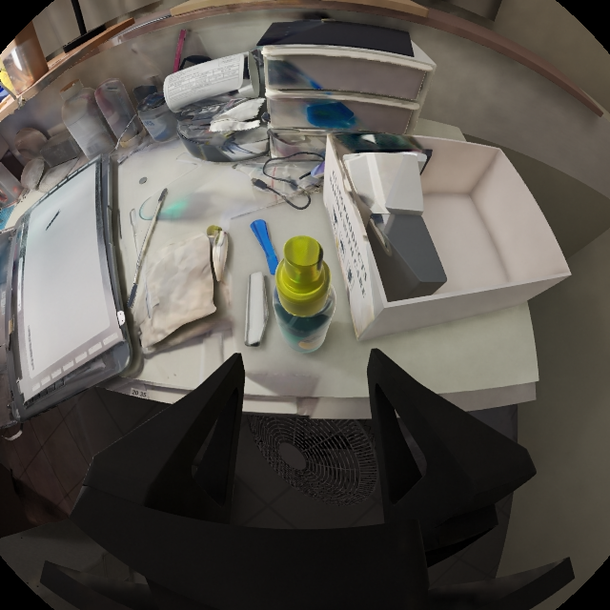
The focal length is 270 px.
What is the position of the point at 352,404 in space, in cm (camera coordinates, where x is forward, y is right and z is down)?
(24.1, 4.4, 9.3)

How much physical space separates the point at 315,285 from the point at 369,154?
154 millimetres

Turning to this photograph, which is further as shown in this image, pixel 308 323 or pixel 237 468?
pixel 237 468

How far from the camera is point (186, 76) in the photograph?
0.25m

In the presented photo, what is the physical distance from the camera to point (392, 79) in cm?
20.4

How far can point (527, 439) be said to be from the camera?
901 mm

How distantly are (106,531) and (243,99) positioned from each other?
1.310ft

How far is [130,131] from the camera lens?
330 mm

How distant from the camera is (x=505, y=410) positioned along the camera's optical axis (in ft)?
3.38

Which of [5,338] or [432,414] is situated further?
[5,338]

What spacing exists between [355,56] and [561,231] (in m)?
0.93

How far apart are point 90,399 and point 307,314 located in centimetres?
147.7

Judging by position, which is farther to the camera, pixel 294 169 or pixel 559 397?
pixel 559 397

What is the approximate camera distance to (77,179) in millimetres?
308

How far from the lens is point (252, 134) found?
29.6cm

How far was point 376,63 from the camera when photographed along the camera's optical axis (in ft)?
0.62

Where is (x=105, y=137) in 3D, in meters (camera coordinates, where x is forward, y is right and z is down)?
(0.324, -0.352, -0.295)
